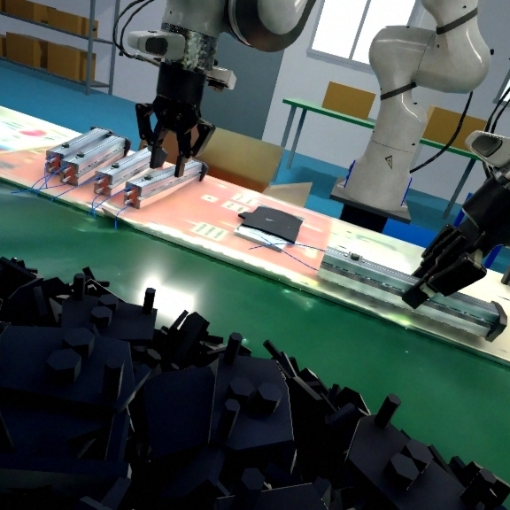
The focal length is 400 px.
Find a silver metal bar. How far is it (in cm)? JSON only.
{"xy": [148, 191], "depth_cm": 62.2}
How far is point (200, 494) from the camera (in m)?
0.132
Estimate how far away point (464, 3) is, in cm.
74.7
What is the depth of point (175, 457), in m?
0.152
